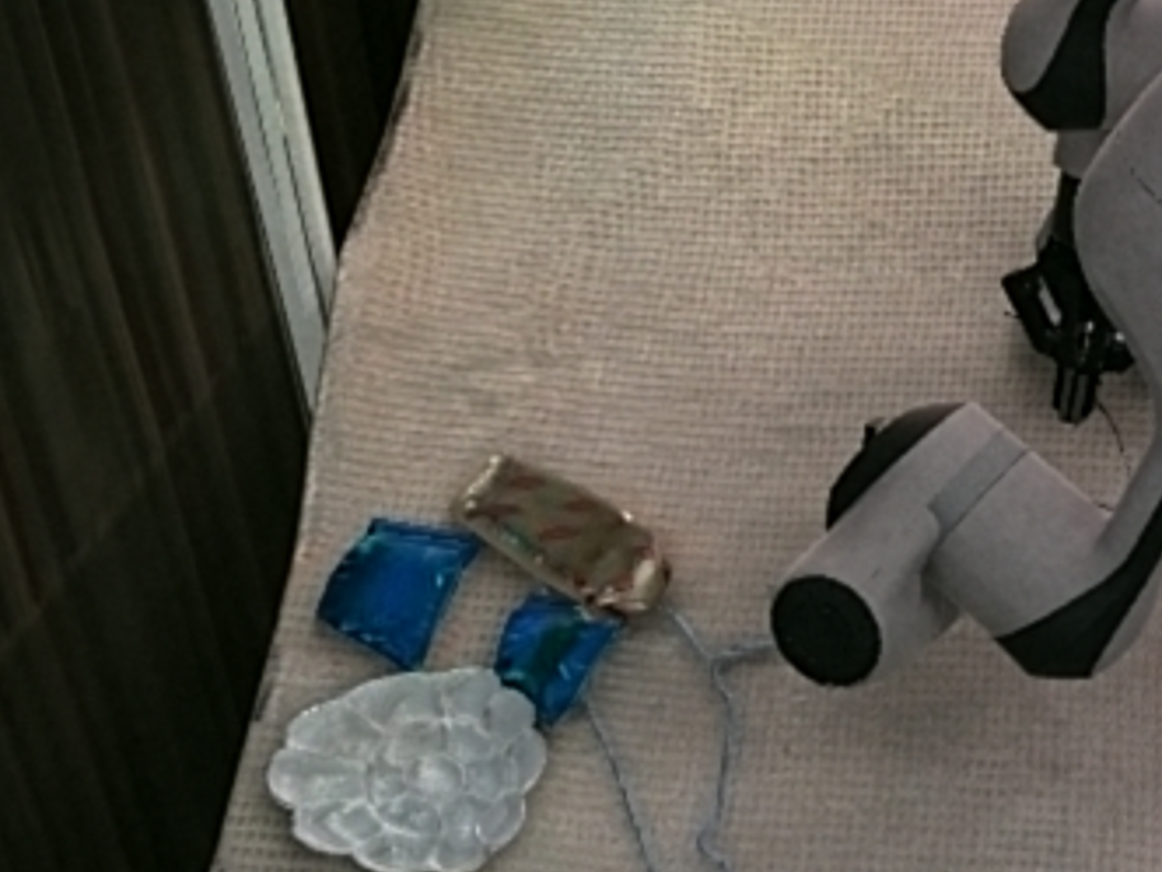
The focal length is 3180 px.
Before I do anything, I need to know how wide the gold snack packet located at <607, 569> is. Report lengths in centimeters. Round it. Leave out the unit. 7
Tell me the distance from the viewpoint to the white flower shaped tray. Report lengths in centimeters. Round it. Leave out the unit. 210
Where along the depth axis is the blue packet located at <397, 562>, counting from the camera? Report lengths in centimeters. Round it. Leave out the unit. 220
